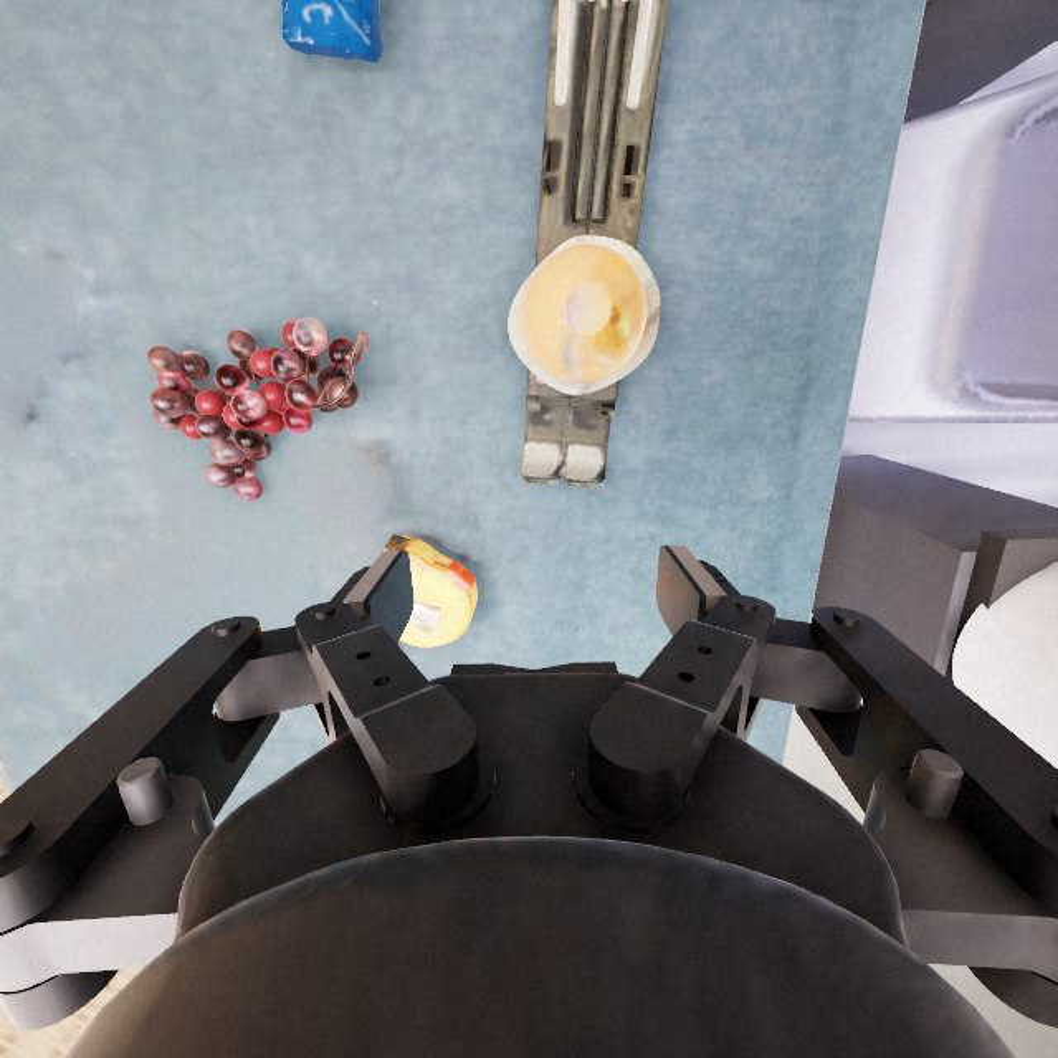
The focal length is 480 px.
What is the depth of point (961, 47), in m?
0.38
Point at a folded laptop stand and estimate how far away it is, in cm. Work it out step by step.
Pixel: (615, 157)
Edge pixels: (544, 130), (651, 138)
Size in pixels = sqrt((651 - 544)^2 + (138 - 130)^2) = 107 px
True size: about 5.6 cm
Depth = focal length * true size / size in pixels = 480 * 5.6 / 107 = 25.1 cm
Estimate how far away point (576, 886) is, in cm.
2.5
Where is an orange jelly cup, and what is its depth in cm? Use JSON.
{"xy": [602, 300], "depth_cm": 22.2}
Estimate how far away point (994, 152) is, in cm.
36.4
